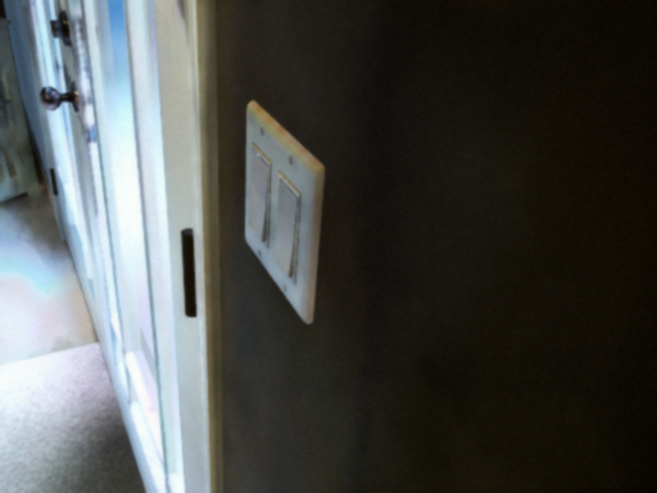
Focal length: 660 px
depth of pixel (452, 479): 0.31 meters.
pixel (388, 229) distance from viewpoint: 0.32 meters.
pixel (497, 378) compared to pixel (100, 321), nearer: Pixel (497, 378).
pixel (497, 378) → pixel (388, 229) length: 0.09 meters.
